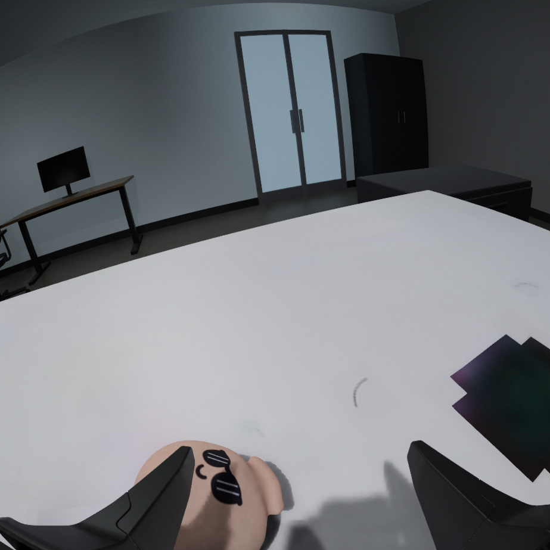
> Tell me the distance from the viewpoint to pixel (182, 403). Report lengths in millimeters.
273
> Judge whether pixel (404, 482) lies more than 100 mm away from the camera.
Yep.
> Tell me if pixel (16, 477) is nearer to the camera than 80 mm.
Nope.
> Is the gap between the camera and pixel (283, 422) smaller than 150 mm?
Nope.
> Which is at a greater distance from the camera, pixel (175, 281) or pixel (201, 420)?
pixel (175, 281)
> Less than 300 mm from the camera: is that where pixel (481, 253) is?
Nope.
